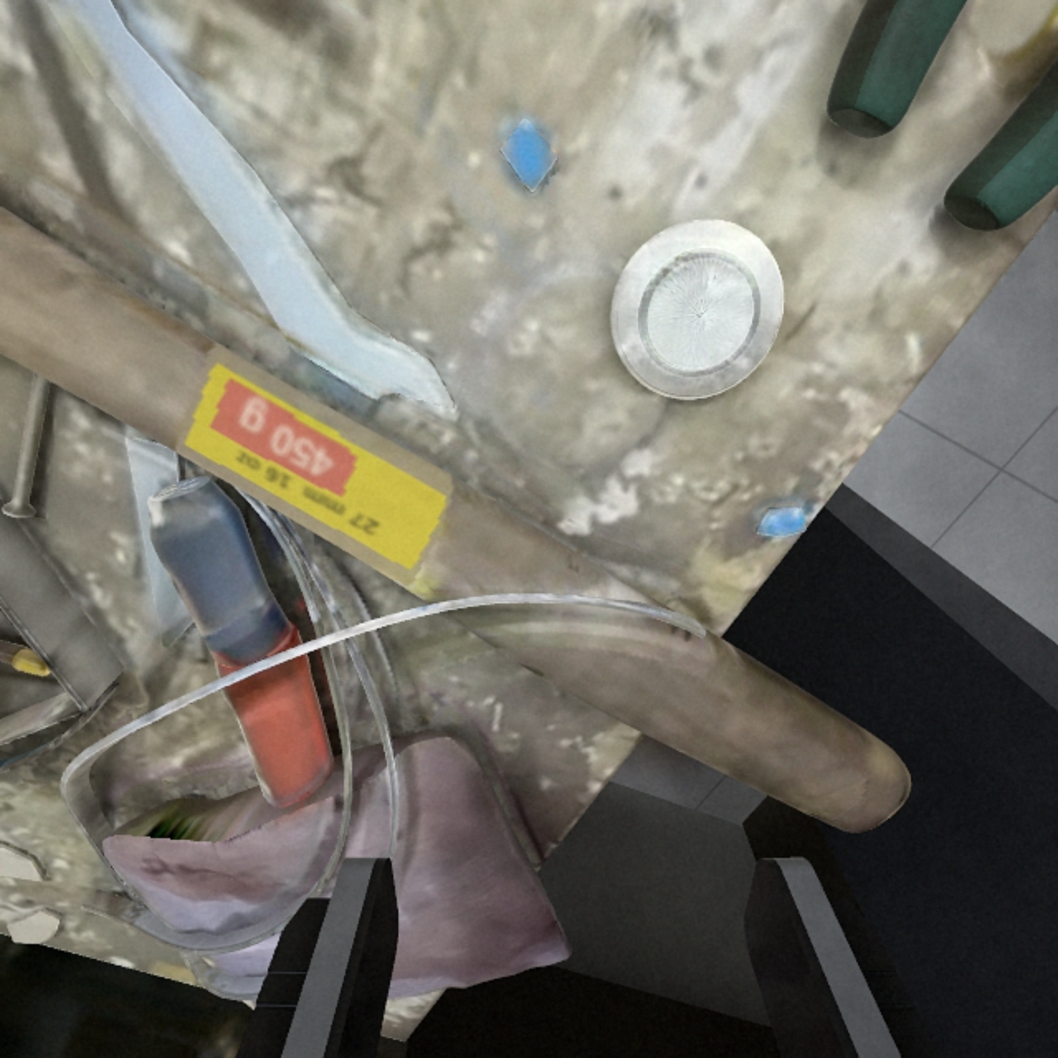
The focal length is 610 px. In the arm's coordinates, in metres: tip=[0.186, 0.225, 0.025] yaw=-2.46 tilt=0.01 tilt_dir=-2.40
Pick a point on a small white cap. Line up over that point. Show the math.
Small white cap: at (708, 293)
Where the gripper would land: (556, 675)
Offset right in the image ≈ 0.033 m
Offset up in the image ≈ 0.089 m
Image right, in the arm's axes = (cos(yaw), sin(yaw)) = (cos(-2.46), sin(-2.46)) = (-0.777, -0.630)
Image up, in the arm's axes = (-sin(yaw), cos(yaw)) = (0.630, -0.777)
Move = offset right * image right + offset up * image up = 0.033 * (-0.777, -0.630) + 0.089 * (0.630, -0.777) = (0.030, -0.090) m
New position = tip + move = (0.186, 0.225) + (0.030, -0.090) = (0.216, 0.135) m
Length of the move = sqrt(0.030^2 + (-0.090)^2) = 0.095 m
Lined up already (within 0.02 m)? 0.095 >= 0.02, so no
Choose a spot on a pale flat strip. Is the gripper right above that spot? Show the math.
Pale flat strip: at (271, 247)
Where the gripper would land: (556, 675)
Offset right in the image ≈ -0.064 m
Offset up in the image ≈ 0.098 m
Image right, in the arm's axes = (cos(yaw), sin(yaw)) = (cos(-2.46), sin(-2.46)) = (-0.777, -0.630)
Image up, in the arm's axes = (-sin(yaw), cos(yaw)) = (0.630, -0.777)
Move = offset right * image right + offset up * image up = -0.064 * (-0.777, -0.630) + 0.098 * (0.630, -0.777) = (0.111, -0.036) m
New position = tip + move = (0.186, 0.225) + (0.111, -0.036) = (0.297, 0.189) m
Length of the move = sqrt(0.111^2 + (-0.036)^2) = 0.117 m
Lined up (within 0.02 m)? 0.117 >= 0.02, so no
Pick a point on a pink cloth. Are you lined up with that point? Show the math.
Pink cloth: at (476, 923)
Where the gripper would land: (556, 675)
Offset right in the image ≈ -0.023 m
Offset up in the image ≈ -0.110 m
Image right, in the arm's axes = (cos(yaw), sin(yaw)) = (cos(-2.46), sin(-2.46)) = (-0.777, -0.630)
Image up, in the arm's axes = (-sin(yaw), cos(yaw)) = (0.630, -0.777)
Move = offset right * image right + offset up * image up = -0.023 * (-0.777, -0.630) + (-0.110) * (0.630, -0.777) = (-0.051, 0.100) m
New position = tip + move = (0.186, 0.225) + (-0.051, 0.100) = (0.135, 0.325) m
Length of the move = sqrt((-0.051)^2 + 0.100^2) = 0.112 m
Lined up (within 0.02 m)? 0.112 >= 0.02, so no
